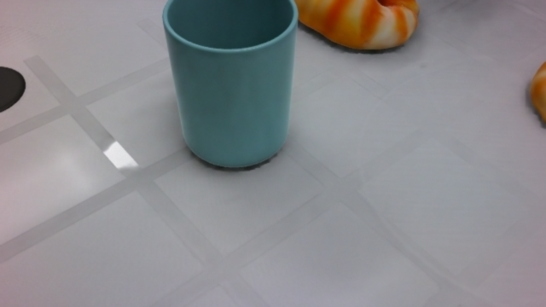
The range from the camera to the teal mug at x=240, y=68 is 31.1cm.
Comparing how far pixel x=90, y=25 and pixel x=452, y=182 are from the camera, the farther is pixel x=90, y=25.
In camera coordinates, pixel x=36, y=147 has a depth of 38.8cm.
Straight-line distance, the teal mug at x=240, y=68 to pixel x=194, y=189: 9.3cm.
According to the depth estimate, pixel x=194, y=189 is 36.5cm from the camera.
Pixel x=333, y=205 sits 35.8cm from the camera.
